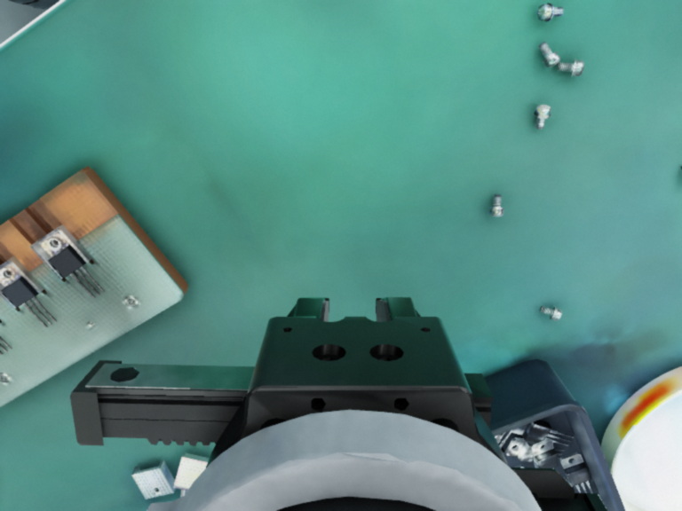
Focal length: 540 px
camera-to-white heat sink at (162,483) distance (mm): 260
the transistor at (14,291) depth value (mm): 211
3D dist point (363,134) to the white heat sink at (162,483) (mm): 192
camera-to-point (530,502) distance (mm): 76
